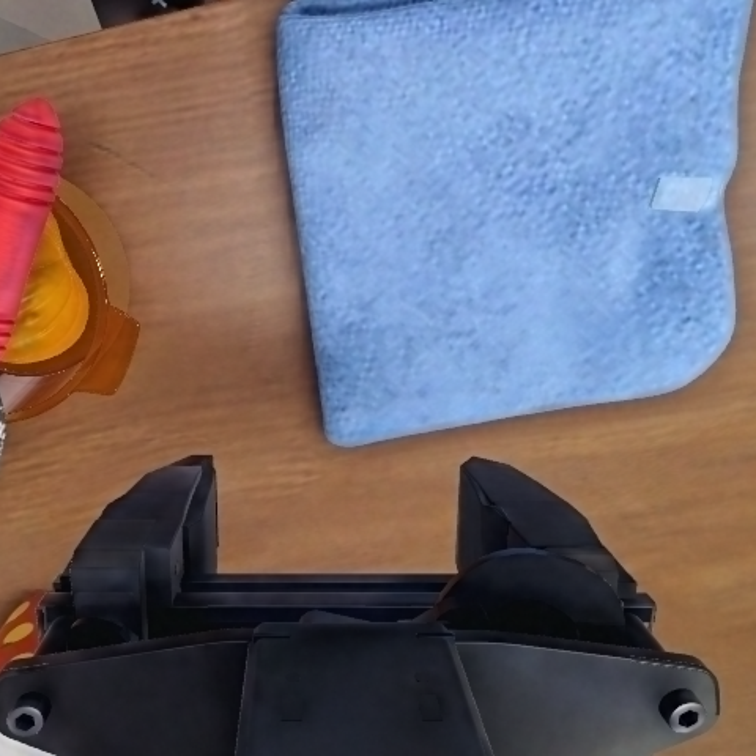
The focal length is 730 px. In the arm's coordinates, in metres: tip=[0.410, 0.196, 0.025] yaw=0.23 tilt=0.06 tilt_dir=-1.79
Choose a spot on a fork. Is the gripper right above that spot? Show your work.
Fork: at (22, 163)
Where the gripper would land: (328, 379)
Gap right in the picture ≈ -0.087 m
Gap up in the picture ≈ 0.074 m
Picture right, in the arm's axes = (cos(yaw), sin(yaw)) = (cos(0.23), sin(0.23)) = (0.974, 0.228)
Picture up, in the arm's axes = (-sin(yaw), cos(yaw)) = (-0.228, 0.974)
Move = gap right × picture right + gap up × picture up = -0.087 × (0.974, 0.228) + 0.074 × (-0.228, 0.974) = (-0.102, 0.052) m
New position = tip + move = (0.410, 0.196) + (-0.102, 0.052) = (0.308, 0.248) m
Distance to move = √((-0.102)² + 0.052²) = 0.114 m
Lined up (within 0.02 m)? 0.114 ≥ 0.02, so no
